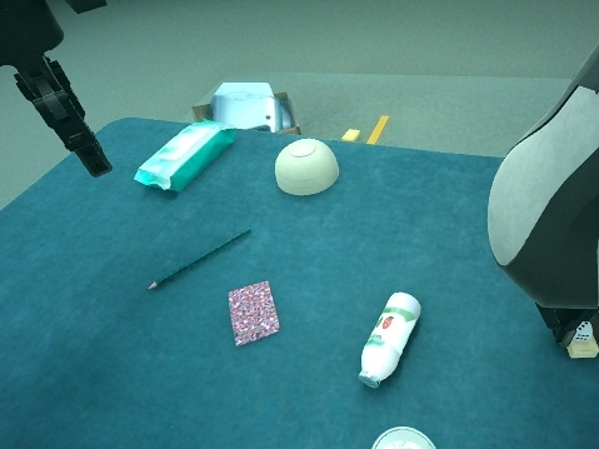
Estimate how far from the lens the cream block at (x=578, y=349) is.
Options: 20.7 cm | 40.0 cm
40.0 cm
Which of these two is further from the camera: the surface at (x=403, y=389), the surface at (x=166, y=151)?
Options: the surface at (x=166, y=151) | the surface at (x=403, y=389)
the surface at (x=166, y=151)
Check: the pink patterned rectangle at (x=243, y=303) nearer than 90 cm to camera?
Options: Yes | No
Yes
